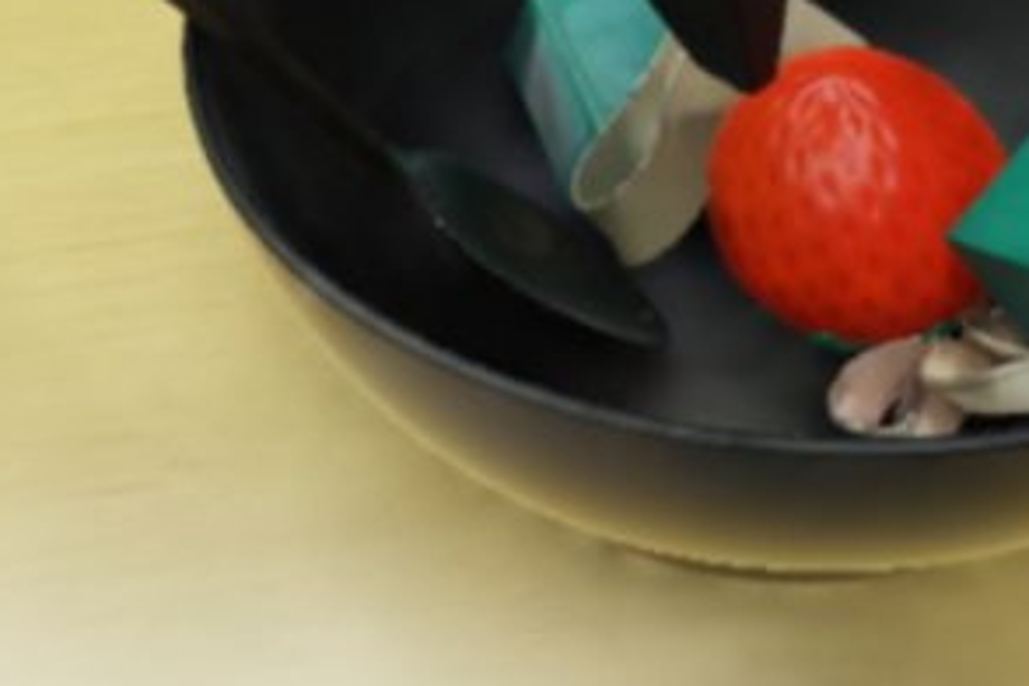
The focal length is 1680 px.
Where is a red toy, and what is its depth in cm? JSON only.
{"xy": [873, 204], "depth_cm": 23.6}
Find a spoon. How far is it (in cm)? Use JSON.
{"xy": [568, 264], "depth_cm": 26.9}
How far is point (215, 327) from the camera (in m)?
0.287
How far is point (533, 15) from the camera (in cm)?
28.6
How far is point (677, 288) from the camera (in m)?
0.273
